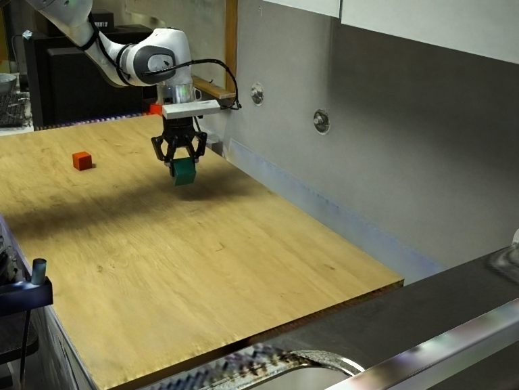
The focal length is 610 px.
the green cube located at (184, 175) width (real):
5 cm
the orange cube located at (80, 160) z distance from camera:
168 cm
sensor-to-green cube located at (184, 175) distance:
150 cm
